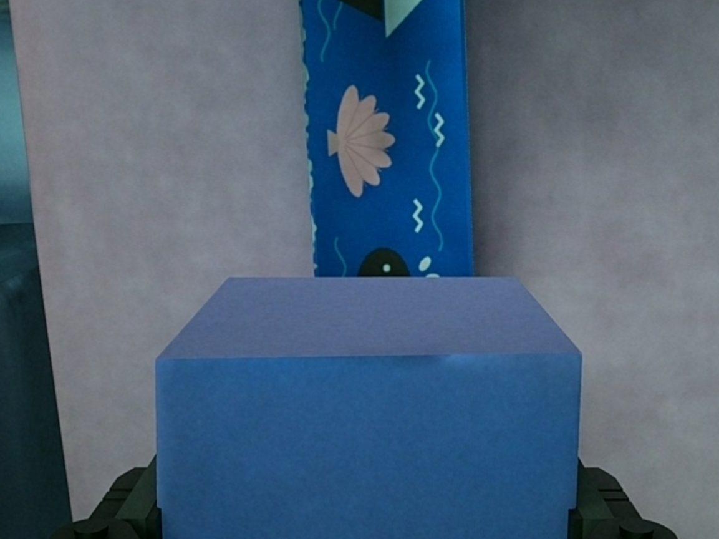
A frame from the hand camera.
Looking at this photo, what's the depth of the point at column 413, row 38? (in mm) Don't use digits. Two hundred forty-two millimetres.
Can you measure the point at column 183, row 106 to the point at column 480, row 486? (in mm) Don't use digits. One hundred ninety-two millimetres.
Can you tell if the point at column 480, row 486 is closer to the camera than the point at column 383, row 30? Yes.
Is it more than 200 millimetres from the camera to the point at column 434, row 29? Yes.
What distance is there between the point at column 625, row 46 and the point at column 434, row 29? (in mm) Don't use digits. Eighty-four millimetres.
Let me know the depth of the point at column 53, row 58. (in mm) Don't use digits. Two hundred ninety-seven millimetres.
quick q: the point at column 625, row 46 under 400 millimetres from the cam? Yes.
